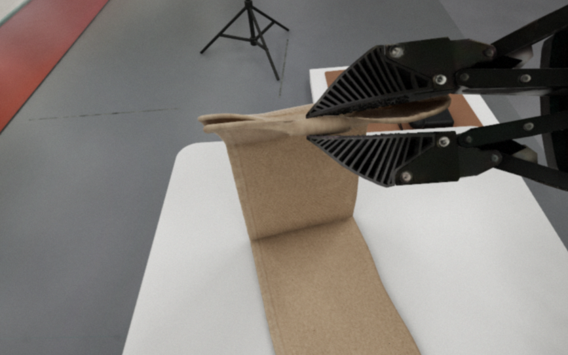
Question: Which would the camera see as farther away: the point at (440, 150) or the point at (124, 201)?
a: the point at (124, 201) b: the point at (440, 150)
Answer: a

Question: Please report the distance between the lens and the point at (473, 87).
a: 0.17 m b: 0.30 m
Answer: a

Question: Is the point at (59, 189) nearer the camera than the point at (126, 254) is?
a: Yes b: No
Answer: b

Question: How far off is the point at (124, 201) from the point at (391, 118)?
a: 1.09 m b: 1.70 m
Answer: b

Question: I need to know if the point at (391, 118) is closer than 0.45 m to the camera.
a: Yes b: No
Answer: a

